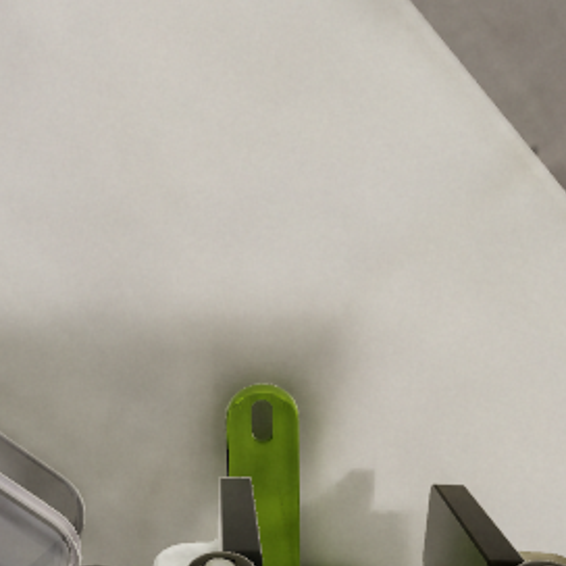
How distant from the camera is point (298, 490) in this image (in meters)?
0.196

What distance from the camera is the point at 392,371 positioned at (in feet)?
0.624

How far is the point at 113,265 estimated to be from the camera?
0.172m

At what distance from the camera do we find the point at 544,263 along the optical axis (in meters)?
0.182

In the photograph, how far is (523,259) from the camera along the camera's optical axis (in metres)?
0.181

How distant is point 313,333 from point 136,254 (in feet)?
0.153

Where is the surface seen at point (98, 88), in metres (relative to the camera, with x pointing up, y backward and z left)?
(0.040, -0.156, 0.039)

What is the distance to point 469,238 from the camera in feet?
0.584

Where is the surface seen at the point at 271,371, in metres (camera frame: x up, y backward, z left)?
(-0.023, -0.187, 0.003)

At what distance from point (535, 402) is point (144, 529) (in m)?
0.109

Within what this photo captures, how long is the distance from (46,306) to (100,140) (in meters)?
0.042

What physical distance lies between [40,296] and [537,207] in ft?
0.375

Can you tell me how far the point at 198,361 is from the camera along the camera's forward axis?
0.184 m

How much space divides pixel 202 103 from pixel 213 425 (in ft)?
0.265

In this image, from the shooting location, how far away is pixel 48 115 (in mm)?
157

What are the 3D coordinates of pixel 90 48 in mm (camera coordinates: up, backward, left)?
(47, -153, 39)

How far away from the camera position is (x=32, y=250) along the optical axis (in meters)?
0.168
